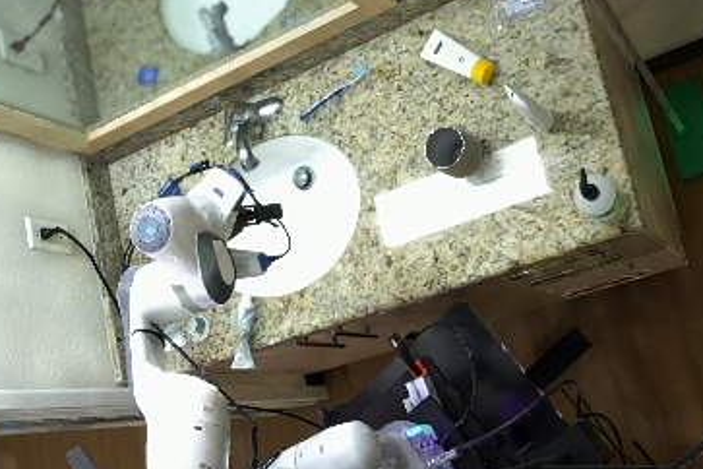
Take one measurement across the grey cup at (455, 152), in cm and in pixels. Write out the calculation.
Actual span ≈ 11.0 cm
Edges: (428, 139), (480, 165)
Span in the image = √((480 - 428)² + (165 - 139)²) = 58 px
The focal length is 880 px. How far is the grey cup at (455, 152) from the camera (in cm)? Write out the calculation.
Distance = focal length × actual span / span in the image = 880 × 11.0 / 58 = 166.9 cm
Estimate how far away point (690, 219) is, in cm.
229.6
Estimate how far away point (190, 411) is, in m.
1.153
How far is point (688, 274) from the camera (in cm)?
229.1
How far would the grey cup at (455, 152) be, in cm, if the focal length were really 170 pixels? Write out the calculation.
Distance = focal length × actual span / span in the image = 170 × 11.0 / 58 = 32.2 cm
